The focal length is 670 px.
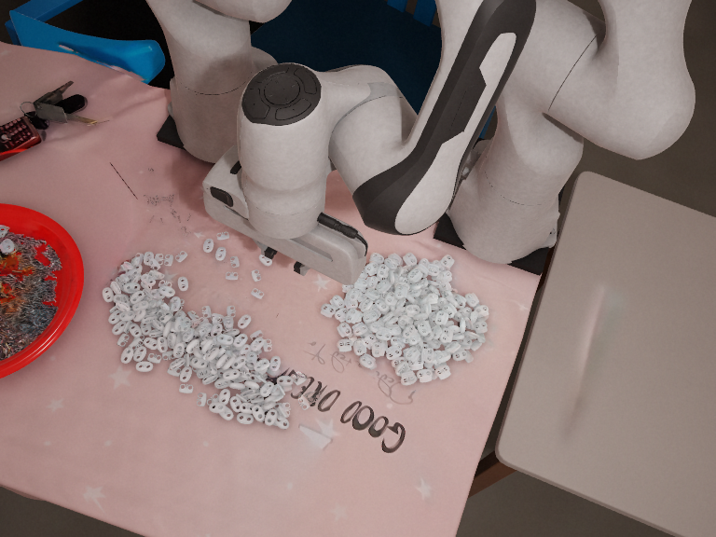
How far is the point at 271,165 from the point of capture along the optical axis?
23.87 inches

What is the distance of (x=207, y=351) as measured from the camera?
35.26 inches

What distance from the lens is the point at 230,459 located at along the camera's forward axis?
85.0 cm

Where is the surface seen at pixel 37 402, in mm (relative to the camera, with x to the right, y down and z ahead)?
(-415, 173, 861)

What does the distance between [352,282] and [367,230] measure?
0.872 feet

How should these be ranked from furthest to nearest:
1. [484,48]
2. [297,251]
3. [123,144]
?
[123,144] → [297,251] → [484,48]

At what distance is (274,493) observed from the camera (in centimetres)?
83.6

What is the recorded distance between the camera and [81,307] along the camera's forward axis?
92.2 centimetres

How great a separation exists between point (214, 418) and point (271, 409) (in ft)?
0.251

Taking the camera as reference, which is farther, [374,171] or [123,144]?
[123,144]

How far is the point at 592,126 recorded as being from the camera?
2.307ft

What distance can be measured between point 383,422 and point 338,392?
0.072 metres

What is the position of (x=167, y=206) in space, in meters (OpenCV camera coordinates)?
(-0.288, -0.094, 1.003)

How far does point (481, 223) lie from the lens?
953mm

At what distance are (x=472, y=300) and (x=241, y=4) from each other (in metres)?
0.508

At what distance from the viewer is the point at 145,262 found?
95.2 cm

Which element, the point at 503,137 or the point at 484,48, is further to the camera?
the point at 503,137
